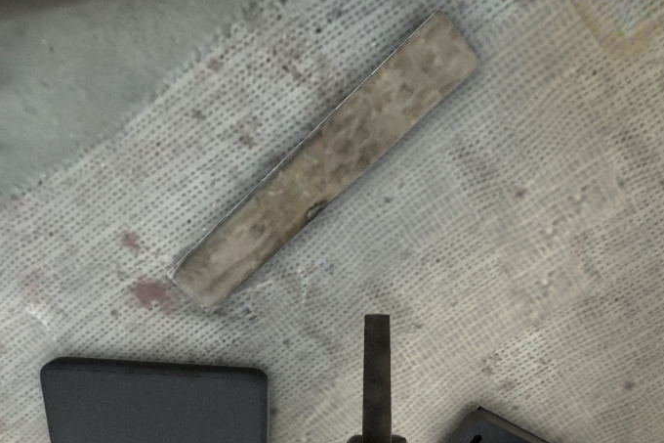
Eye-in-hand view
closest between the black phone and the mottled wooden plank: The mottled wooden plank.
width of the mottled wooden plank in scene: 3.6 cm.
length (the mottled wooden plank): 21.8 cm.
